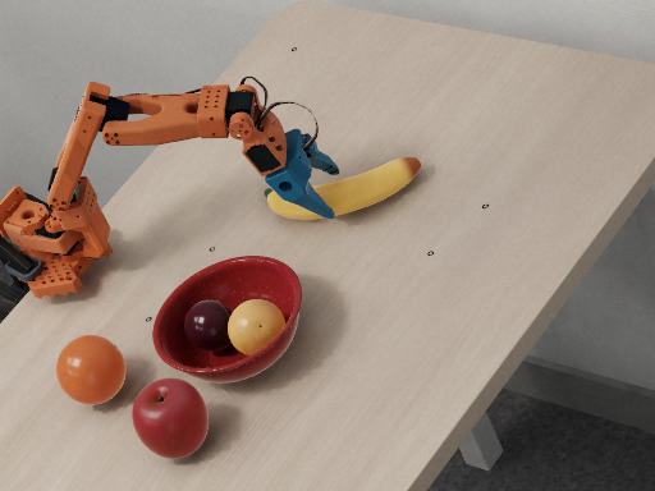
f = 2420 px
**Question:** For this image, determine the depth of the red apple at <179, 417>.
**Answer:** roughly 2.39 m

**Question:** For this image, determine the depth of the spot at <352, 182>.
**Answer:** roughly 2.60 m

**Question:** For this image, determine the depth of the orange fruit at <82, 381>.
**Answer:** roughly 2.49 m

